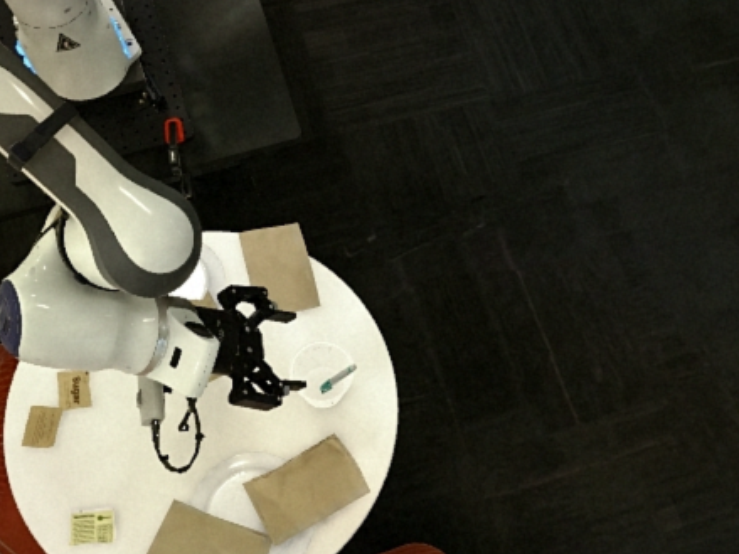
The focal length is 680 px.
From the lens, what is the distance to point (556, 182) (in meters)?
2.057

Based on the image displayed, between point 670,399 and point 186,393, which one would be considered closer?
point 186,393

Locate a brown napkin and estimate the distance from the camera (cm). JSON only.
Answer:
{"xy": [290, 271], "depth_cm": 114.2}

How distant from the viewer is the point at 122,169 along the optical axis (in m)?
0.574

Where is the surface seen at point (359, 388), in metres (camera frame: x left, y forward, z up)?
(0.016, 1.073, -0.179)

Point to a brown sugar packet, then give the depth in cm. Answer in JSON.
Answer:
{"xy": [69, 394], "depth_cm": 104.4}

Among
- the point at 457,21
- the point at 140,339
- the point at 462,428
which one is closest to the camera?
the point at 140,339

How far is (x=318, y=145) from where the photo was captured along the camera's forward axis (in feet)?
6.793

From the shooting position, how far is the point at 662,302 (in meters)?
1.925

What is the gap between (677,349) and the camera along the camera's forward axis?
6.146ft

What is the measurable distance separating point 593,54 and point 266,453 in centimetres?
180.1

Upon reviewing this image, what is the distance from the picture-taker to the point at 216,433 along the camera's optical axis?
103.4 centimetres

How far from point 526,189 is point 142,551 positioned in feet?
4.915

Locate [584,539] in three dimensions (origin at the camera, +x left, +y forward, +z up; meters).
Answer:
(-0.548, 1.671, -0.668)

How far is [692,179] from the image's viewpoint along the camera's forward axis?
2.082 metres

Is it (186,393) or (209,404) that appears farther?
(209,404)

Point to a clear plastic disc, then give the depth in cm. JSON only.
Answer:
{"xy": [216, 499], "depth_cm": 98.4}

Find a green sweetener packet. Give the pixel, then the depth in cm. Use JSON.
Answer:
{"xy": [93, 527], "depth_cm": 97.0}

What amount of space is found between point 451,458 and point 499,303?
0.457 metres

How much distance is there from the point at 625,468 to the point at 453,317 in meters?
0.604

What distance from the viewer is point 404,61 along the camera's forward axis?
2199 mm
